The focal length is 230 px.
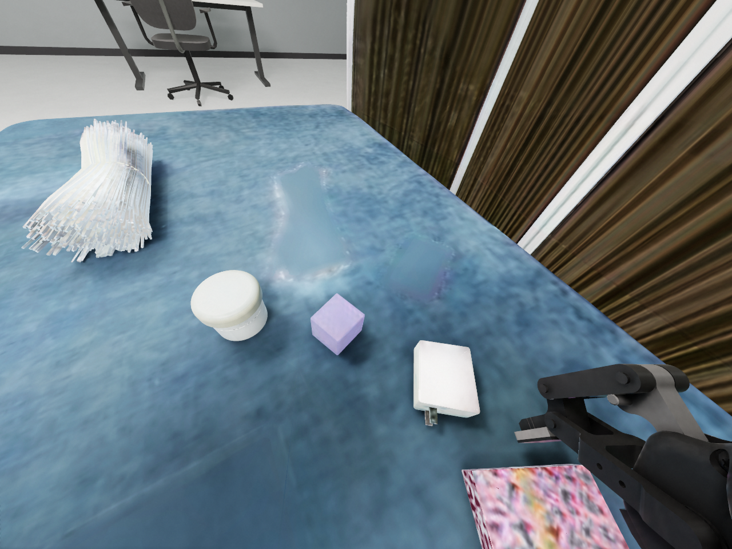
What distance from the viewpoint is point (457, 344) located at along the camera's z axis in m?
0.245

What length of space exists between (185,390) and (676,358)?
2.651 feet

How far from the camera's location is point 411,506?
0.164 meters

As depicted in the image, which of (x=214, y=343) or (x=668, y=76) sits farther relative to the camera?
(x=668, y=76)

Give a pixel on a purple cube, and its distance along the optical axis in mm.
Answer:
(337, 332), 205 mm

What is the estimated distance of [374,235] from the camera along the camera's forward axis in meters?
0.342

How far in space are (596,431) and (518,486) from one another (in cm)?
7.1

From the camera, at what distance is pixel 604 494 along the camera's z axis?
7.04 inches

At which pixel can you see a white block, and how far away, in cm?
(450, 380), 19.6 cm

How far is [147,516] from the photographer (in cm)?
15.0

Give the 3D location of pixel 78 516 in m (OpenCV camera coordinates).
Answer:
(-0.183, 0.154, 0.148)

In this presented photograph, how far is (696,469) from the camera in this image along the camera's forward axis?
84mm

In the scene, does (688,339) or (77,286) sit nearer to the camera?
(77,286)

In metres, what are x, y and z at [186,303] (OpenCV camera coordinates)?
(-0.191, 0.031, 0.247)

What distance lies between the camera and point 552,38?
1.958 feet

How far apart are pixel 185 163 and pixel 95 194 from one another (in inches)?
8.14

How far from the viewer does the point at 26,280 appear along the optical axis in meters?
0.247

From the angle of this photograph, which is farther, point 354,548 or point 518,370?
point 518,370

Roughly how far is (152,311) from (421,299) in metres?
0.288
